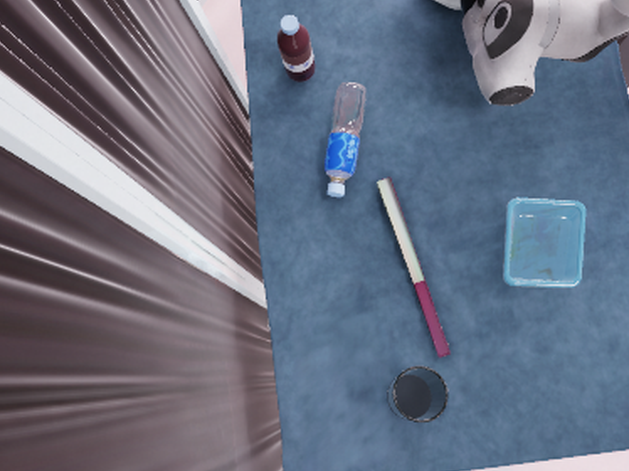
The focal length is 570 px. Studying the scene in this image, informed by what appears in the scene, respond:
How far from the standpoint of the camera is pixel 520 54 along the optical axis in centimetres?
86.0

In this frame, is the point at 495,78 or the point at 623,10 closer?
the point at 623,10

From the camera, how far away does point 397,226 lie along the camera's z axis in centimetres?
101.1

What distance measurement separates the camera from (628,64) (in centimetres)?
147.7

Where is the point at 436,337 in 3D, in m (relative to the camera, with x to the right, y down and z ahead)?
(0.210, 0.174, 0.976)

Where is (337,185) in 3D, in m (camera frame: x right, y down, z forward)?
(0.042, -0.088, 1.013)

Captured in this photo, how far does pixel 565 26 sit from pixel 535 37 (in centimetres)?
4.8

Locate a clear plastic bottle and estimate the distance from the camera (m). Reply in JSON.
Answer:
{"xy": [342, 165], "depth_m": 1.007}

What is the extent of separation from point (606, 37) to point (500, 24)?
0.504ft

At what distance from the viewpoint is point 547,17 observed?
827 millimetres

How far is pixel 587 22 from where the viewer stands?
0.845 m

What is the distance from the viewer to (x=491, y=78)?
2.969 feet

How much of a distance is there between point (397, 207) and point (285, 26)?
1.203 feet

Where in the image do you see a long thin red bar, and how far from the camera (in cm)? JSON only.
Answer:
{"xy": [397, 222], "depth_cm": 101.2}

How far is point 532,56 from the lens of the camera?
862mm

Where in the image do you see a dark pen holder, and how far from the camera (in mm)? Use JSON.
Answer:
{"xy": [414, 399], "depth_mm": 966}

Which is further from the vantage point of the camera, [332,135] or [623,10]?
[332,135]

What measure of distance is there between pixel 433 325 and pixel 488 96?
1.286 feet

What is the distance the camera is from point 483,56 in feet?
3.029

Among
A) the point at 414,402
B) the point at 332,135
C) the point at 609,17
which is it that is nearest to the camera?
the point at 609,17
